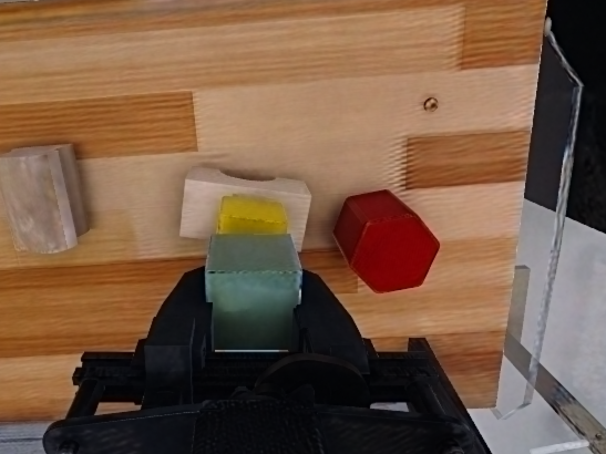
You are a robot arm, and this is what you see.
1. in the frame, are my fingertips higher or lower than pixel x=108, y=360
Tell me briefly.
The fingertips are higher in the frame.
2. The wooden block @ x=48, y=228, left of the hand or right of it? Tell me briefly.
My answer: left.
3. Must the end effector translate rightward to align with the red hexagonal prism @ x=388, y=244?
yes
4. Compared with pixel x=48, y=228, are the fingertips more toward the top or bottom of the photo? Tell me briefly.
The fingertips are nearer the bottom of the photo than pixel x=48, y=228.
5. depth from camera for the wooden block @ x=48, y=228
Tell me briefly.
About 209 mm from the camera.
